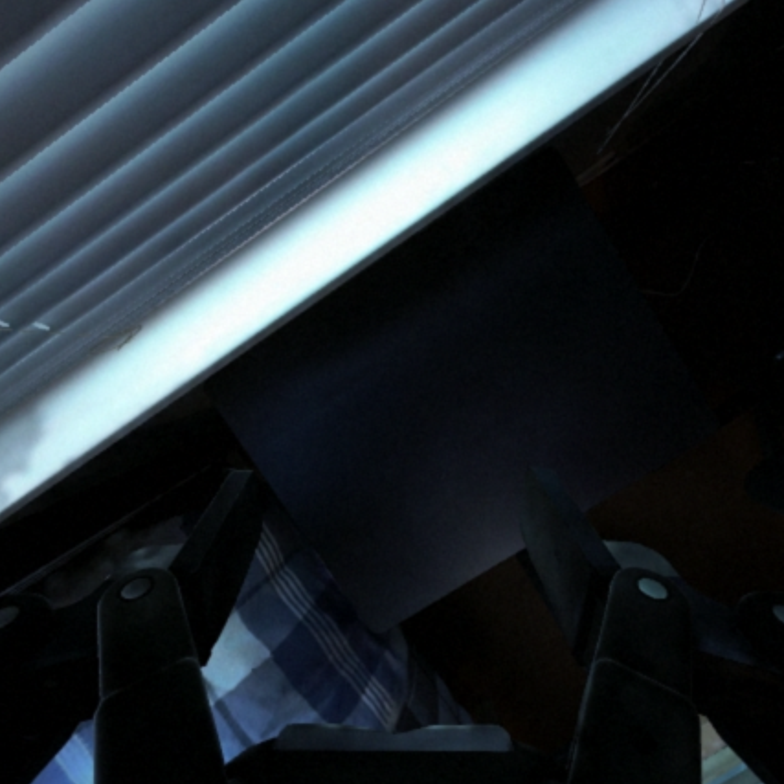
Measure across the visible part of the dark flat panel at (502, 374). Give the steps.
True span ~ 47.9 cm
Endpoints: (292, 515), (638, 284)
Apparent span = sqrt((638 - 292)**2 + (515 - 284)**2) = 416 px
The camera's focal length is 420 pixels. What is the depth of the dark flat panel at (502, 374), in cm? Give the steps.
Distance from the camera = focal length * true span / apparent span = 420 * 47.9 / 416 = 48.4 cm
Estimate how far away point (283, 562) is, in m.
0.63
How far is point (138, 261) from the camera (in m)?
0.19
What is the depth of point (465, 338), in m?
0.47
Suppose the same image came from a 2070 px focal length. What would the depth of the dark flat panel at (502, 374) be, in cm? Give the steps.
Distance from the camera = focal length * true span / apparent span = 2070 * 47.9 / 416 = 238.3 cm
